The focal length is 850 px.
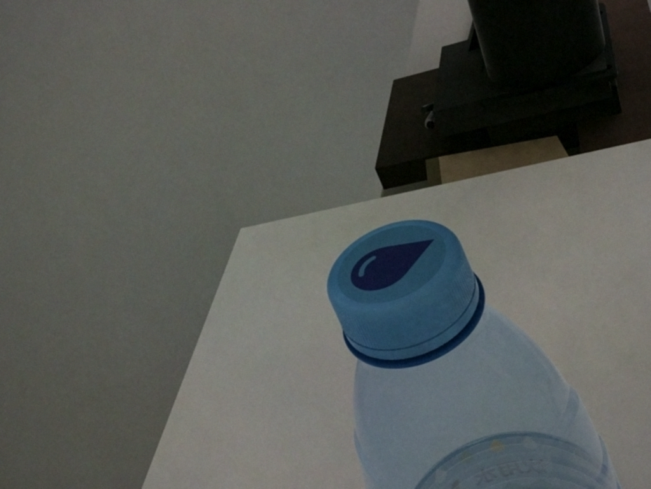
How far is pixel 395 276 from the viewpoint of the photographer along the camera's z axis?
176mm

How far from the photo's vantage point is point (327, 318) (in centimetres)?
43.4

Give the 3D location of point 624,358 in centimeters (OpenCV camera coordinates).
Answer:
(12.1, 4.6, 34.4)

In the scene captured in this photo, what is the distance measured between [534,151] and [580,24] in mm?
78

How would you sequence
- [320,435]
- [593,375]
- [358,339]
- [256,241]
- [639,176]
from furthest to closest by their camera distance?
[256,241] → [639,176] → [320,435] → [593,375] → [358,339]

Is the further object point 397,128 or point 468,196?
point 397,128

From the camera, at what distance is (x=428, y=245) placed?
18.0 cm

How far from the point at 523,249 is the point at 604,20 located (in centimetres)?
20.1

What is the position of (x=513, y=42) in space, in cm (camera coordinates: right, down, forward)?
(10.8, -11.6, 48.6)

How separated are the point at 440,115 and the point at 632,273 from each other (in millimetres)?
186

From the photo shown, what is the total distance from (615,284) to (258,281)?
0.20m

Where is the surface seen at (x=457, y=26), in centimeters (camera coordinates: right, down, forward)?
(11.4, -18.8, 73.1)

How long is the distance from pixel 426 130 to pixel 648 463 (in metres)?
0.32

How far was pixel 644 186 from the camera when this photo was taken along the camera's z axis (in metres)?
0.42

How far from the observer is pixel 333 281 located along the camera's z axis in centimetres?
18.3

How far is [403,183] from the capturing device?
22.58 inches

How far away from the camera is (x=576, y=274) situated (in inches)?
15.37

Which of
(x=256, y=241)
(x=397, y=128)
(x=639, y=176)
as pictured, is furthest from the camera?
(x=397, y=128)

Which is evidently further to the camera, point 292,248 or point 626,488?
point 292,248

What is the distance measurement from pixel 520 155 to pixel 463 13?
0.27 m

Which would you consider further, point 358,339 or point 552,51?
point 552,51

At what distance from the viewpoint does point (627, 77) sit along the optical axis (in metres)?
0.54

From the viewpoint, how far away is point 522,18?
47.4cm
